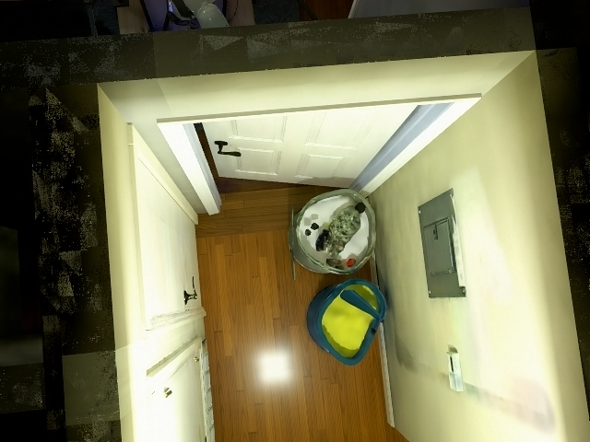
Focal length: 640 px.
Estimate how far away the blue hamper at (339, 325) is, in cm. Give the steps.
Actual size: about 43.2 cm
Endpoints: (325, 350), (365, 280)
Size in pixels = sqrt((365 - 325)^2 + (350 - 280)^2) = 81 px
Depth = focal length * actual size / size in pixels = 640 * 43.2 / 81 = 341.3 cm
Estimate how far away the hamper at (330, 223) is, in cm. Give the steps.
Actual size: about 44.2 cm
Endpoints: (327, 192), (336, 273)
Size in pixels = sqrt((336 - 327)^2 + (273 - 192)^2) = 81 px
Depth = focal length * actual size / size in pixels = 640 * 44.2 / 81 = 349.2 cm
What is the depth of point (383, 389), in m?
3.842
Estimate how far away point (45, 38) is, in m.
3.950
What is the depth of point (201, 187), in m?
2.936
